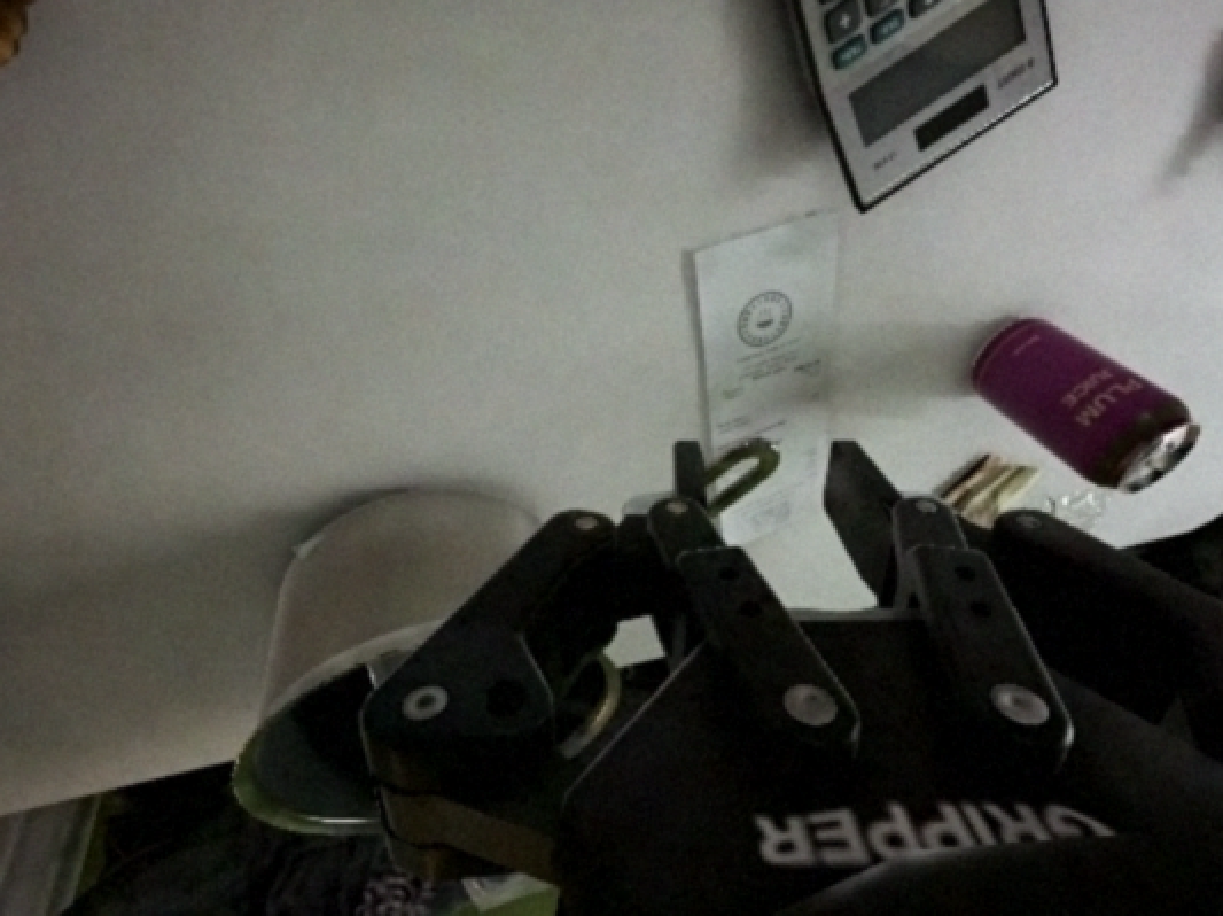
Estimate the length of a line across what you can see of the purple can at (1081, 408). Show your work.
True size ~ 6.6 cm
Edges: (1054, 454), (1111, 358)
Apparent size = sqrt((1111 - 1054)**2 + (454 - 358)**2) = 112 px
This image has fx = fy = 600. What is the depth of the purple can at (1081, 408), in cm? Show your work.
Distance = focal length * true size / apparent size = 600 * 6.6 / 112 = 35.4 cm
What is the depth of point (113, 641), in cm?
30.9
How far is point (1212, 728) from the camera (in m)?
0.080
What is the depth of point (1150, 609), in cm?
9.6
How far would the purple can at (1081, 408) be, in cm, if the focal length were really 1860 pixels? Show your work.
Distance = focal length * true size / apparent size = 1860 * 6.6 / 112 = 109.6 cm
